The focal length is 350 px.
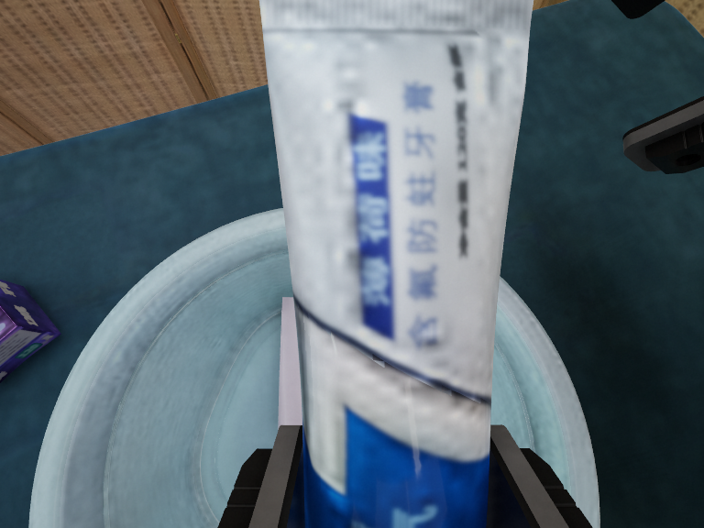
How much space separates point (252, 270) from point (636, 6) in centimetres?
23.7

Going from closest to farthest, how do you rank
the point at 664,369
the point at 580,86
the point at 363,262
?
the point at 363,262 → the point at 664,369 → the point at 580,86

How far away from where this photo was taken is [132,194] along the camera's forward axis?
307 millimetres

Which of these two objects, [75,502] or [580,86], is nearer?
[75,502]

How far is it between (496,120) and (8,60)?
3.748 ft

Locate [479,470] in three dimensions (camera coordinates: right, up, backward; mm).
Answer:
(26, -42, -70)

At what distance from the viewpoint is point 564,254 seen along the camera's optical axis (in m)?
0.293

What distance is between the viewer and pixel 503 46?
7.0 centimetres

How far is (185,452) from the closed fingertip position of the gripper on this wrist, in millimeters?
202

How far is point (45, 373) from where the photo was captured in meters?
0.258

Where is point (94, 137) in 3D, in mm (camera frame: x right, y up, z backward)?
(-242, 119, -326)

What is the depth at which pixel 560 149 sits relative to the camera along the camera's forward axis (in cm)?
32.7

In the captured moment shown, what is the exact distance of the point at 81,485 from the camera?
0.164 metres

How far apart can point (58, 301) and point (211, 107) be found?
21.6 centimetres

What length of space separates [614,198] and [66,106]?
1201 mm

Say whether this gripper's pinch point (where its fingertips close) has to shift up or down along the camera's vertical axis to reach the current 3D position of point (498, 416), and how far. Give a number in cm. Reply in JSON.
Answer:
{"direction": "down", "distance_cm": 4.1}

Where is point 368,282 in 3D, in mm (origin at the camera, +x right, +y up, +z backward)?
(3, -3, -64)

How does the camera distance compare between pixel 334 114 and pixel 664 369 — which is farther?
pixel 664 369

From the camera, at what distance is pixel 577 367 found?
264 mm

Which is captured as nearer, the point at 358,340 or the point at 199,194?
the point at 358,340

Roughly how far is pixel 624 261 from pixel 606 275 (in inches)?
0.87

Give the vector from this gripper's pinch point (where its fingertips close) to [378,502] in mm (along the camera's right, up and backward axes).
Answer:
(-5, 5, 20)

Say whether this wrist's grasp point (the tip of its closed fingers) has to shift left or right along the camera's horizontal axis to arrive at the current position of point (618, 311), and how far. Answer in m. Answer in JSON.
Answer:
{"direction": "right", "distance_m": 0.204}

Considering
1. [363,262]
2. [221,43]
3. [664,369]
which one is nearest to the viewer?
[363,262]

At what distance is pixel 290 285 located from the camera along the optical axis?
0.822ft

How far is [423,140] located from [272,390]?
0.753 ft

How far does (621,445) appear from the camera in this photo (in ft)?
0.809
